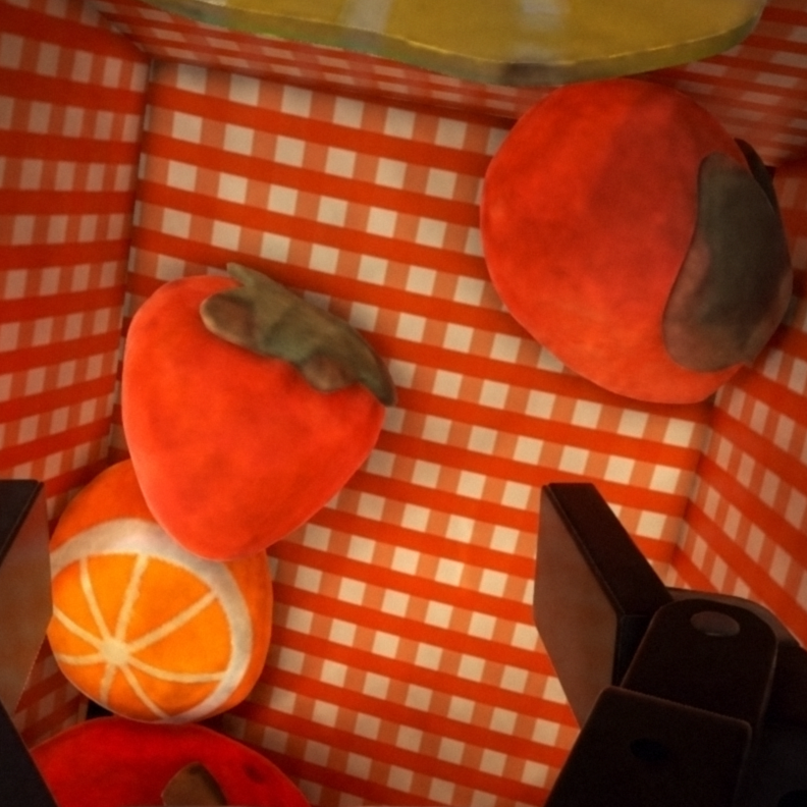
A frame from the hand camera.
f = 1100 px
Hey, how wide's the plush strawberry at (x=205, y=399)?
a. 2 inches b. 4 inches c. 21 inches d. 10 inches
Answer: a. 2 inches
Looking at this photo, what's the depth of the plush strawberry at (x=205, y=399)?
a. 4 inches b. 7 inches
Answer: b. 7 inches
